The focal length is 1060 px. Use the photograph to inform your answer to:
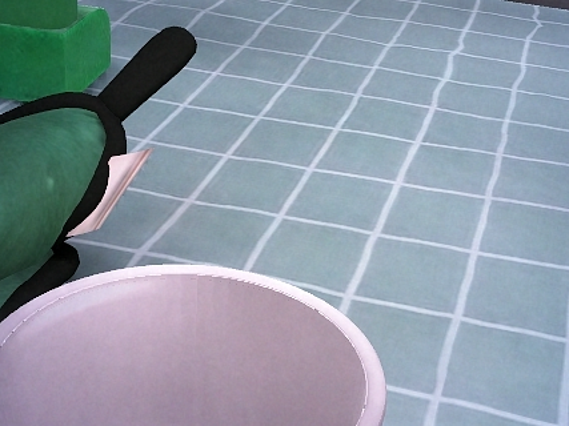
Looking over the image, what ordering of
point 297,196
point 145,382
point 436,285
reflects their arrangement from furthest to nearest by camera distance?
point 297,196 → point 436,285 → point 145,382

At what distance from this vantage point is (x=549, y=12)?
718 mm

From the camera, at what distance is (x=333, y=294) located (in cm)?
37.8

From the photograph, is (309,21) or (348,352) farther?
(309,21)

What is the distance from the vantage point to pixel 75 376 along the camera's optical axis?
0.217 metres

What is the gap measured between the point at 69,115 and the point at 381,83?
0.256 m

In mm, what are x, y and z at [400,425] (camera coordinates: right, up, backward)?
(35, -63, -316)

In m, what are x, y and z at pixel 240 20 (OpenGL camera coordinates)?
(-0.027, 0.118, -0.651)

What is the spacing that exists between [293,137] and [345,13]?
0.207 metres

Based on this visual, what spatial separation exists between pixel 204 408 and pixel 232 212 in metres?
0.202

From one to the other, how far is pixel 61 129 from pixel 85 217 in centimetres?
3.0

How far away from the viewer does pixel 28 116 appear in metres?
0.351

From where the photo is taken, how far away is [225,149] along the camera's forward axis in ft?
1.587

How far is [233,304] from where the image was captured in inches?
8.72

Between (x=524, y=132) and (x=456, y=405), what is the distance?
0.747 ft

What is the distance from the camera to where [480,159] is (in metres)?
0.488

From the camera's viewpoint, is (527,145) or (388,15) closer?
(527,145)

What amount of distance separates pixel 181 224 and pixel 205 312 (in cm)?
19.6

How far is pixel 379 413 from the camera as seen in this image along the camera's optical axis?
7.18 inches

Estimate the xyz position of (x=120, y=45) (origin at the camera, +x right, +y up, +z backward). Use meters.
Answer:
(-0.092, 0.093, -0.595)

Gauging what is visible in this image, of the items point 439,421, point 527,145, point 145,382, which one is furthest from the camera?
point 527,145

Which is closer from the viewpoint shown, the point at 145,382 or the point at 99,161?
the point at 145,382

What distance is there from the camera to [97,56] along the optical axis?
1.781ft
